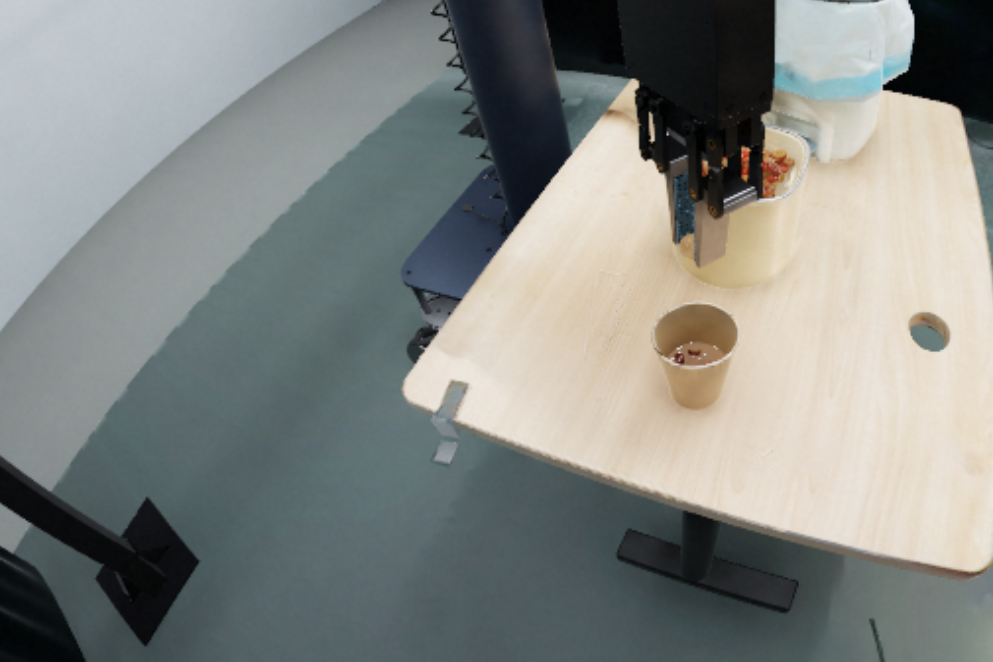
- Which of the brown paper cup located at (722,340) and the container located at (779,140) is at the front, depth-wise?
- The brown paper cup.
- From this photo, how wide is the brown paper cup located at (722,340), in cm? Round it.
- 7 centimetres.
